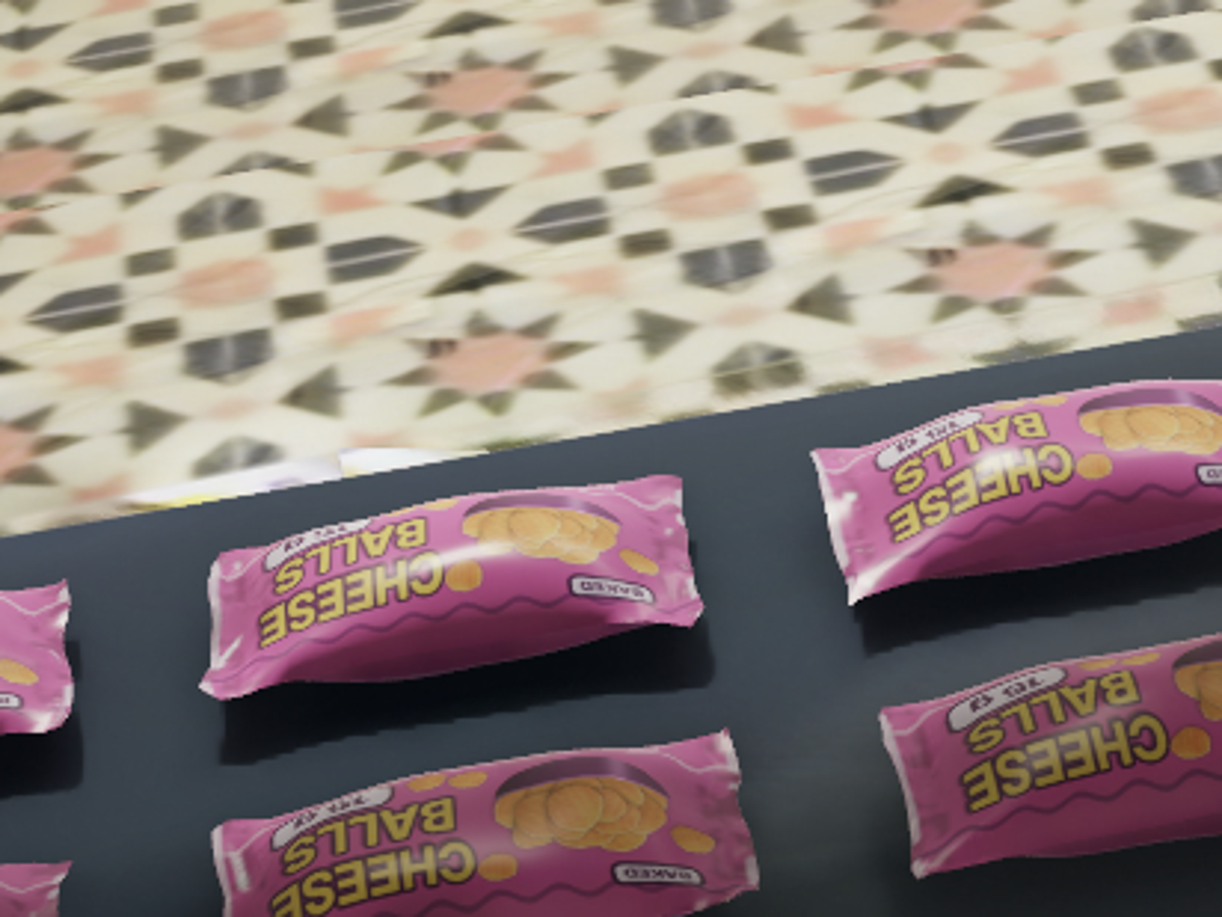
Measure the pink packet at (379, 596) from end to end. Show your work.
Physical size ≈ 13.0 cm
Opposite edges: (213, 624), (687, 545)
Size in pixels = √((687 − 213)² + (624 − 545)²) = 481 px
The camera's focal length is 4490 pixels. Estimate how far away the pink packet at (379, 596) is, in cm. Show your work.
Distance = focal length × physical size / size in pixels = 4490 × 13.0 / 481 = 121.4 cm
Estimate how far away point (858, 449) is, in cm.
125.5
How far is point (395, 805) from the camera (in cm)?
110.4
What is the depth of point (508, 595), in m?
1.192
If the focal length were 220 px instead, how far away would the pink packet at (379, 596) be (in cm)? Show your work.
Distance = focal length × physical size / size in pixels = 220 × 13.0 / 481 = 5.9 cm
